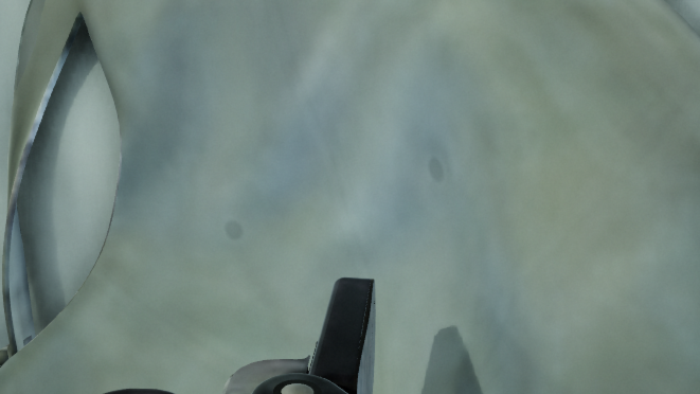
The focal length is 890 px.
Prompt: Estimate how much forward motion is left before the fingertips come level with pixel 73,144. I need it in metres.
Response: 0.063 meters.

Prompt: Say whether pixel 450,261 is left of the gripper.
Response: Yes.

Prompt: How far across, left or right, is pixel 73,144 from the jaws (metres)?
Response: Left by 0.127 meters.

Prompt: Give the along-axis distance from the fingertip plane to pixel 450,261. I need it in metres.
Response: 0.007 meters.

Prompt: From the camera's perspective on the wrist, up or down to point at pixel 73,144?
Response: Up.

